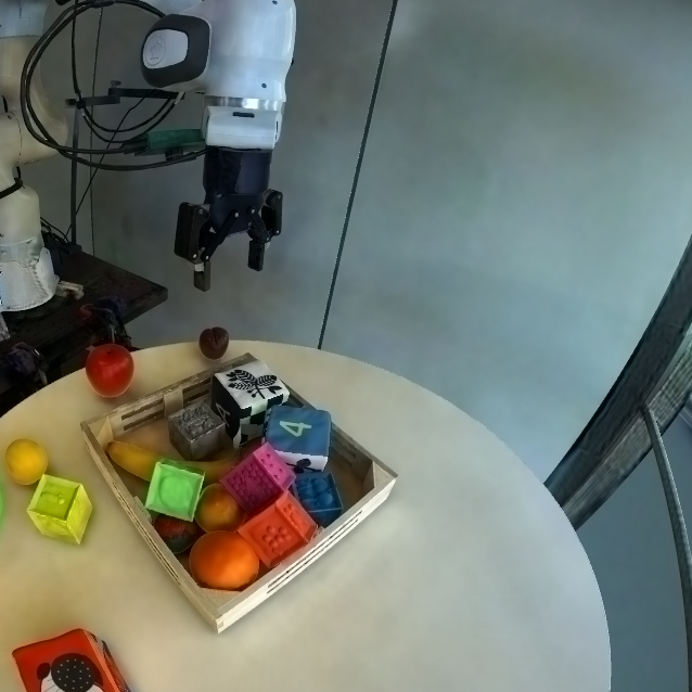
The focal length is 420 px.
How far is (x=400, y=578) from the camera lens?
440mm

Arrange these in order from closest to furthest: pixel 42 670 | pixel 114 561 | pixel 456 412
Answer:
pixel 42 670, pixel 114 561, pixel 456 412

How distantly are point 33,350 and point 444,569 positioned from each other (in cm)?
72.6

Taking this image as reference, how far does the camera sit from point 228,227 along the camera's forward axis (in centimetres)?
43.1

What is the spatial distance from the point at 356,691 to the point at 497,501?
0.343 meters

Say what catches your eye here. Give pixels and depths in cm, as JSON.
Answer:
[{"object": "red apple", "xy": [114, 364], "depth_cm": 52.5}, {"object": "yellow fruit", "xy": [23, 455], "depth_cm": 38.4}, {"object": "red block", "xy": [294, 525], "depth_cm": 37.4}, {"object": "lime yellow block", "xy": [56, 496], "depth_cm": 35.9}, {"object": "magenta block", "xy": [246, 476], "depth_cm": 41.2}]

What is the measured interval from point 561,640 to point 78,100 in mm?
1120

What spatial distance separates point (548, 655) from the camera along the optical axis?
14.48 inches

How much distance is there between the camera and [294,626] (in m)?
0.368

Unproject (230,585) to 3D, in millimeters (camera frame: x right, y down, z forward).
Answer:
(-107, 227, 342)

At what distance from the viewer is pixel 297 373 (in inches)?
27.98

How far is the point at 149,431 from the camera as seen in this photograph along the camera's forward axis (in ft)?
1.728

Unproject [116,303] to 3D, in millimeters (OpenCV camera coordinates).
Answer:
(-456, -85, 744)

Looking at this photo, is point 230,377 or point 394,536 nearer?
point 394,536

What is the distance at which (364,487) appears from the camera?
52.8cm

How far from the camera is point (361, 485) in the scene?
1.769 feet

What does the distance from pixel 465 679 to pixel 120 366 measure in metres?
0.593

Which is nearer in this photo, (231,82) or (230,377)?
(231,82)
